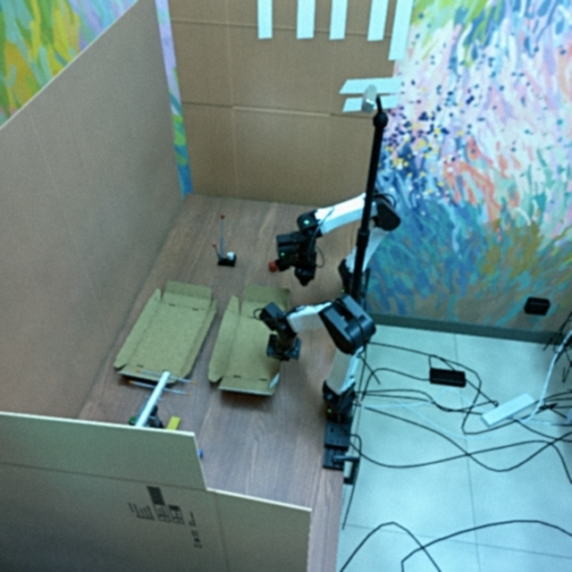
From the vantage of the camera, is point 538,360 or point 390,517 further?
point 538,360

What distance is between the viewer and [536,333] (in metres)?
2.745

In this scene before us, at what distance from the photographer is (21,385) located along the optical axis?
1.304 metres

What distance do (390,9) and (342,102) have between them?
0.354m

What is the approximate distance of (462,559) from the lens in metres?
2.043

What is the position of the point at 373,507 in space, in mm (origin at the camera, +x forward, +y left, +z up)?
(2177, -351, -891)

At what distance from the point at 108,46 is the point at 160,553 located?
1.328m

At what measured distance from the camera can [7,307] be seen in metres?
1.214

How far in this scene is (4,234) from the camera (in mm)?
1176

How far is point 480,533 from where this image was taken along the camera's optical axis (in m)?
2.112

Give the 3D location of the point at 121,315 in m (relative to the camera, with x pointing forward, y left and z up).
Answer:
(1.850, 0.562, -0.103)

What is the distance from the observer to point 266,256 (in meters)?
2.128

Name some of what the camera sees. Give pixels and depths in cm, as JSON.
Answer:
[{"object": "cardboard tray", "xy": [171, 346], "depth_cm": 180.0}, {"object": "white bar", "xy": [152, 408], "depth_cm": 139.3}]

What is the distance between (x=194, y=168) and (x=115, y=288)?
0.764m

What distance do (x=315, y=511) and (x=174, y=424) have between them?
0.472m

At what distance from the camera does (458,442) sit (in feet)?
7.829

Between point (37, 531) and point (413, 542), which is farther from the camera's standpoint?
point (413, 542)

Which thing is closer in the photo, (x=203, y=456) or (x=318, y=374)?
(x=203, y=456)
